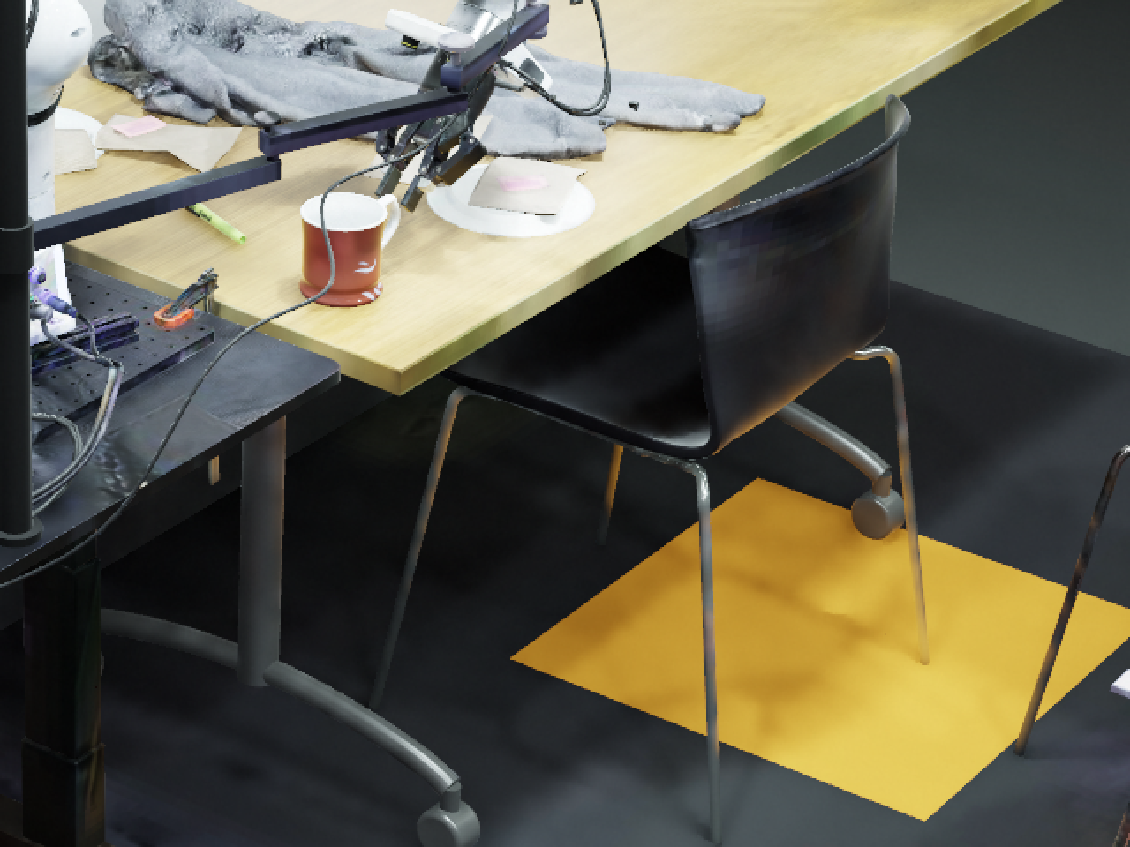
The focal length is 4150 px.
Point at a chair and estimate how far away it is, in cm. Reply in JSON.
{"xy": [753, 327], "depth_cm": 477.9}
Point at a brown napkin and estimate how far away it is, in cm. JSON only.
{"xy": [195, 140], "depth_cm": 477.8}
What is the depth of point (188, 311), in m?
4.347
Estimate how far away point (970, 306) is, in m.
6.278
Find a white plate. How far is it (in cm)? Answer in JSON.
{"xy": [580, 198], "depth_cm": 469.3}
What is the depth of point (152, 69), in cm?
484.1
